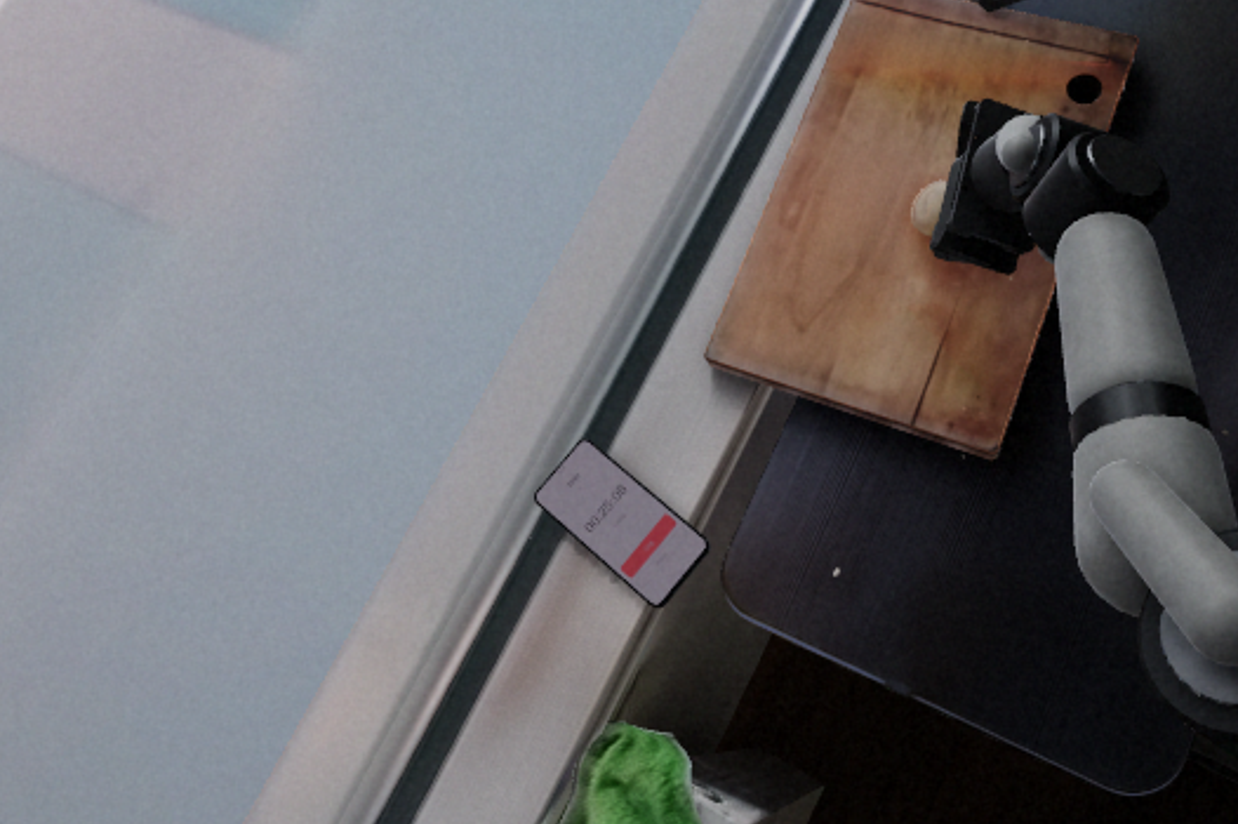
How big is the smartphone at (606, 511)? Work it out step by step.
Actual span: about 15.5 cm
Opposite edges: (555, 468), (686, 578)
Span in pixels = sqrt((686 - 555)^2 + (578 - 468)^2) = 171 px
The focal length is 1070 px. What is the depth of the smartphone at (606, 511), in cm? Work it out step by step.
Distance = focal length * actual span / span in pixels = 1070 * 15.5 / 171 = 97.0 cm
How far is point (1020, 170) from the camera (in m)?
0.670
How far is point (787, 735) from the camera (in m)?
1.507
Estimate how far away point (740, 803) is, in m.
0.919
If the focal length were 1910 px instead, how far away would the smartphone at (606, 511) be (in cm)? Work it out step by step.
Distance = focal length * actual span / span in pixels = 1910 * 15.5 / 171 = 173.1 cm
